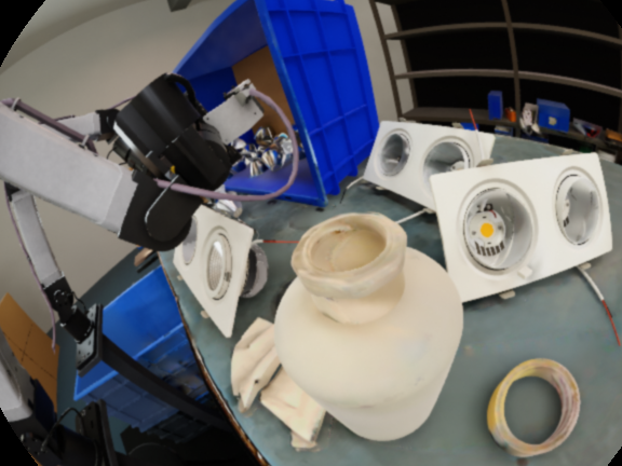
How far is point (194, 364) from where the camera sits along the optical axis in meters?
0.680

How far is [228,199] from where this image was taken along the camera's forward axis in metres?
0.214

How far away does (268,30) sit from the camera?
32.4cm

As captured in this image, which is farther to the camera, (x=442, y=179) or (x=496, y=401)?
(x=442, y=179)

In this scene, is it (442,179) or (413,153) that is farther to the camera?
(413,153)

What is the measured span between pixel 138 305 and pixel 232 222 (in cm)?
96.4

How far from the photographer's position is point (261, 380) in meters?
0.240

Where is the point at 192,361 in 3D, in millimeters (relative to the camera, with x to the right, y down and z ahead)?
(-390, 416, 684)

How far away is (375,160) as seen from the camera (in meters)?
0.529

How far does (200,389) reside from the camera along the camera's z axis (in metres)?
0.749

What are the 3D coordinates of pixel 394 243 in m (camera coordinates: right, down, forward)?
(0.030, 0.004, 0.085)

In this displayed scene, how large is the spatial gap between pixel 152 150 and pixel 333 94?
417 mm

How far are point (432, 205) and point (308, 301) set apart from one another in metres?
0.338

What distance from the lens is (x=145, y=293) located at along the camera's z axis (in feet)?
3.011

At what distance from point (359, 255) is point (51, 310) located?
1.778 ft

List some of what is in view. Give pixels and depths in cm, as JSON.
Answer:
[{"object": "white light fixture", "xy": [539, 223], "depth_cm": 20.7}, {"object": "yellow tape roll", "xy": [499, 426], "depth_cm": 11.7}]

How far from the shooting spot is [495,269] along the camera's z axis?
0.745 feet

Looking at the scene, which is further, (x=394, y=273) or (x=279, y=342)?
(x=279, y=342)
